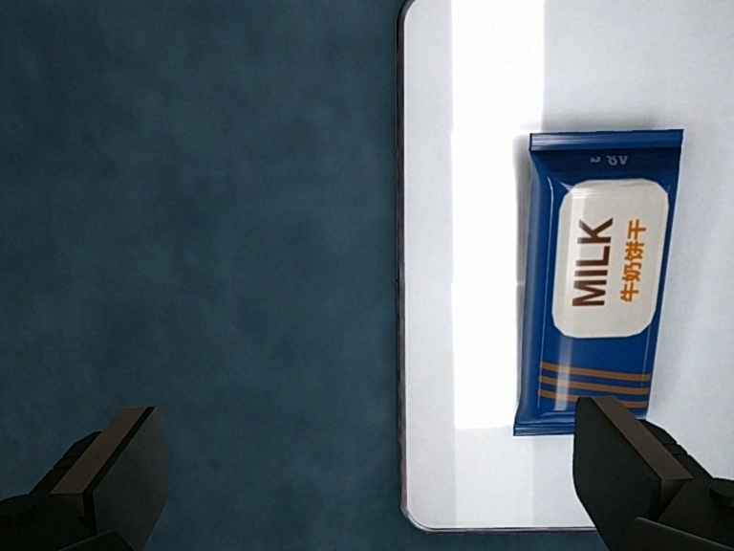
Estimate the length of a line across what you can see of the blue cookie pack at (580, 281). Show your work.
True size ≈ 5.0 cm
Endpoints: (525, 278), (664, 286)
Apparent size = sqrt((664 - 525)^2 + (286 - 278)^2) = 139 px
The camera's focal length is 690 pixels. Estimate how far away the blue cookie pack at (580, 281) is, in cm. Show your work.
Depth = focal length * true size / apparent size = 690 * 5.0 / 139 = 24.8 cm
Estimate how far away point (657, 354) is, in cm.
28.7
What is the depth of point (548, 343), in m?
0.264
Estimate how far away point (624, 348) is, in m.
0.264
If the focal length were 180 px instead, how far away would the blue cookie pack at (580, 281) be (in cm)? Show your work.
Depth = focal length * true size / apparent size = 180 * 5.0 / 139 = 6.5 cm
